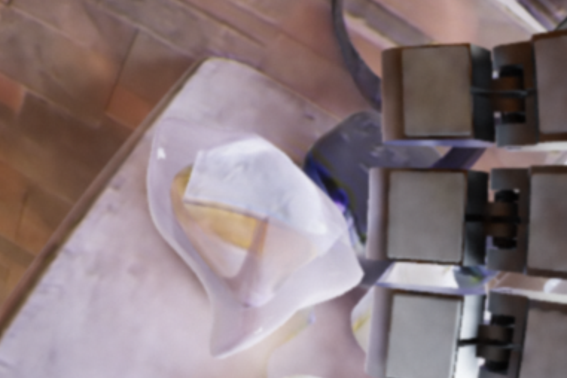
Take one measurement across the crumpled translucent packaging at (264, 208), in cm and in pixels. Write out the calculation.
Actual span ≈ 6.7 cm
Edges: (172, 247), (317, 186)
Span in pixels = √((317 - 172)² + (247 - 186)²) = 157 px
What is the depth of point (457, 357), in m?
0.145
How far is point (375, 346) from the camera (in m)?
0.159
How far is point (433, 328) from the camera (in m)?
0.147
